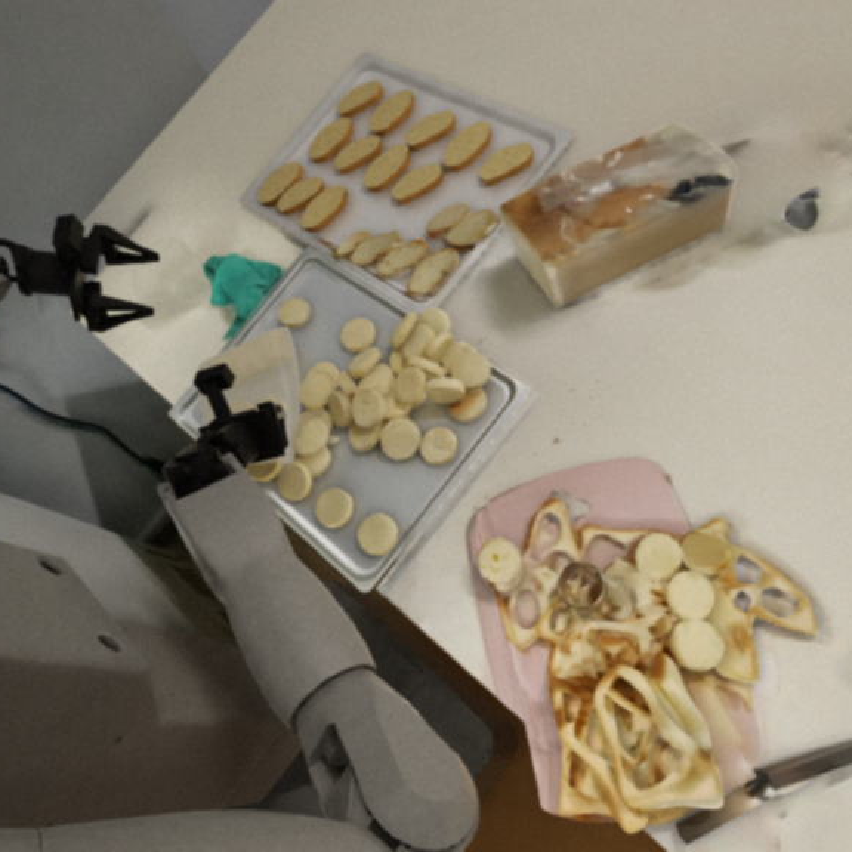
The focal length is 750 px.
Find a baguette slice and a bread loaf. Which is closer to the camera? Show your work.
Baguette slice: pixel (392, 264), depth ≈ 111.7 cm
Bread loaf: pixel (605, 222), depth ≈ 89.3 cm
Depths: 89.3 < 111.7
Closer to the camera: bread loaf
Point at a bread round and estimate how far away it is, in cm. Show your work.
Location: (497, 555)
Edges: (499, 538), (499, 584)
Size in pixels = 584 - 538 = 46 px
Real size ≈ 5.4 cm
Distance = focal length · real size / size in pixels = 750 · 5.4 / 46 = 88.0 cm
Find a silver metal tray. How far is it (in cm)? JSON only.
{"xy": [408, 505], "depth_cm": 98.0}
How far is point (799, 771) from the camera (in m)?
0.72
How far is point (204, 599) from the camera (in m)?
1.84
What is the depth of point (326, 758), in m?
0.69
